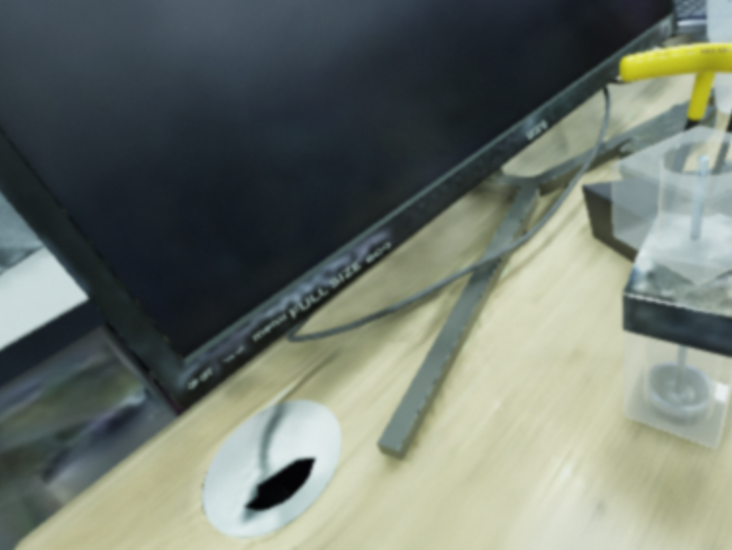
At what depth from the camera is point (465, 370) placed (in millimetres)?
311

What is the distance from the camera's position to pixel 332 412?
32.2 centimetres

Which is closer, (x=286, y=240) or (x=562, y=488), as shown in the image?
(x=562, y=488)

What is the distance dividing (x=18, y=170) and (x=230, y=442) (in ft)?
0.68

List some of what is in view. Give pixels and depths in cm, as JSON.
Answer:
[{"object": "clear rectangular container", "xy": [698, 356], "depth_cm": 18.8}]

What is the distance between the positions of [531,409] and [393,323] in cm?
13.7

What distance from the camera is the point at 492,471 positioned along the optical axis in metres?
0.25

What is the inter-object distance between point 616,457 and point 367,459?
0.14 m

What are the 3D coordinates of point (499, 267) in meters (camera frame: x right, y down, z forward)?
(0.115, -0.007, 0.367)

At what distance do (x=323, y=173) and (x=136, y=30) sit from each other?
120mm

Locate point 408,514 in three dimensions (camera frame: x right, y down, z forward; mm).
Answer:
(26, 129, 248)

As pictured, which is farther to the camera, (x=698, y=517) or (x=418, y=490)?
(x=418, y=490)

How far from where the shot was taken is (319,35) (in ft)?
0.94

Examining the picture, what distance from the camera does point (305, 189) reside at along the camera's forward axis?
0.29 m

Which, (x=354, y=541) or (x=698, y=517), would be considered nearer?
(x=698, y=517)

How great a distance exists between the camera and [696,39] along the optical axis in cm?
69.4

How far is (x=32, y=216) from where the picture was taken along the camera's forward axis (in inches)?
8.72

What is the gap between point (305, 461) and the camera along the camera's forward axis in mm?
1122
